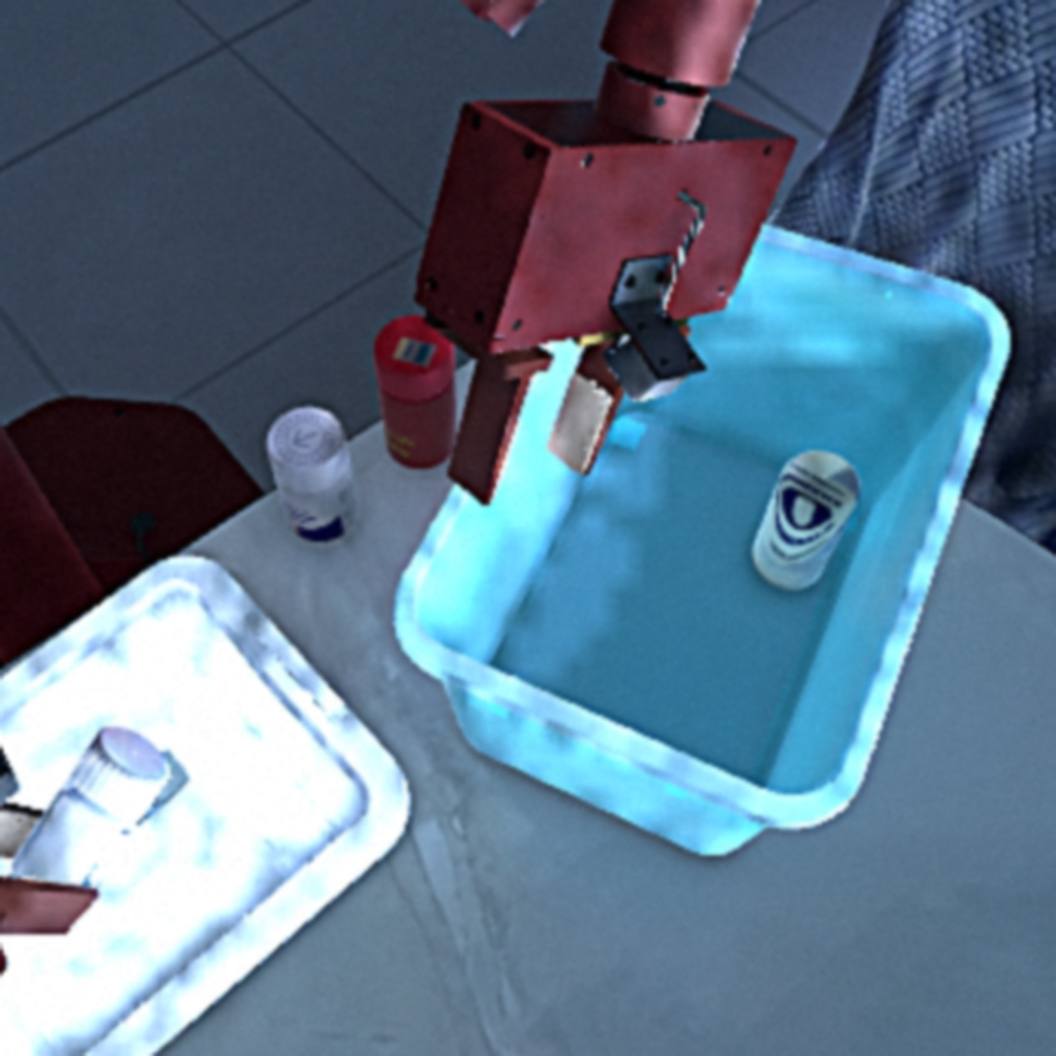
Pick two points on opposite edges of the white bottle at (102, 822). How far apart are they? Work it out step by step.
Physical size ≈ 3.3 cm
Opposite edges: (58, 792), (127, 839)
Size in pixels = √((127 - 58)² + (839 - 792)²) = 83 px
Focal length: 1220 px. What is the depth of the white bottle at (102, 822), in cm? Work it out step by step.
Distance = focal length · physical size / size in pixels = 1220 · 3.3 / 83 = 48.5 cm
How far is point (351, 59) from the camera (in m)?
2.111
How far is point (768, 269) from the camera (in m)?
0.666
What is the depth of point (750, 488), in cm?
76.9
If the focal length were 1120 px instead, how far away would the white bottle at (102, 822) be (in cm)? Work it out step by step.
Distance = focal length · physical size / size in pixels = 1120 · 3.3 / 83 = 44.5 cm
